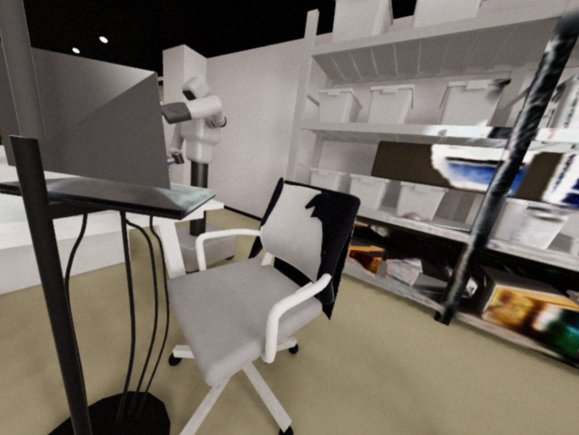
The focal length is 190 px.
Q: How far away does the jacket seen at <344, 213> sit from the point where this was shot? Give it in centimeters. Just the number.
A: 71.2
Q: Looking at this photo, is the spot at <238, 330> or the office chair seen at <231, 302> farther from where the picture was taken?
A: office chair seen at <231, 302>
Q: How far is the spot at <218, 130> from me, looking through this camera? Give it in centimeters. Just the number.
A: 151.3
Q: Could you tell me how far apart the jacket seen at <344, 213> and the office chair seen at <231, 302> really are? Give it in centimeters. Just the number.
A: 51.8
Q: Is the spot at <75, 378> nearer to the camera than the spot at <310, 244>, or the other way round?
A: spot at <75, 378>
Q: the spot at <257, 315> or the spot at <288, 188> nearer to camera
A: spot at <257, 315>
